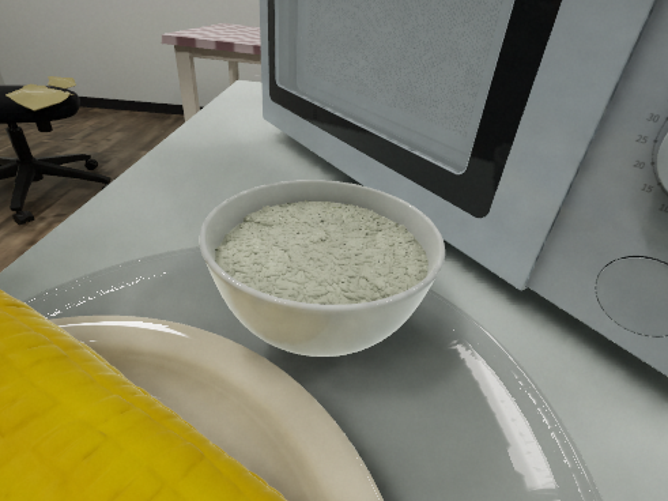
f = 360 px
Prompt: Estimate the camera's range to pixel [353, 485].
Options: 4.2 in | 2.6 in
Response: 4.2 in

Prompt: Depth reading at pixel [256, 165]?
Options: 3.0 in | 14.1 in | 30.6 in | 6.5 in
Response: 14.1 in

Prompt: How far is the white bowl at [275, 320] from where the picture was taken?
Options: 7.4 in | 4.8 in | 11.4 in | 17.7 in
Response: 4.8 in

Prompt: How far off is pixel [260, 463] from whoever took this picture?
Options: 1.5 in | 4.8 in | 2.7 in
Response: 4.8 in

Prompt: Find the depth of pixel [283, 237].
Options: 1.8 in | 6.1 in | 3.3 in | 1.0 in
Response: 6.1 in

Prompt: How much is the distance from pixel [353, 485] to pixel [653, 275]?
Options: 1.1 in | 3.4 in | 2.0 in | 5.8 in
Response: 5.8 in

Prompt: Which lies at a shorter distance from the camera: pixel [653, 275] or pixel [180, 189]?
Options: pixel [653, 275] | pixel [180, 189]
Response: pixel [653, 275]

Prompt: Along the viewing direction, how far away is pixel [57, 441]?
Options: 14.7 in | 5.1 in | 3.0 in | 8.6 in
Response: 3.0 in

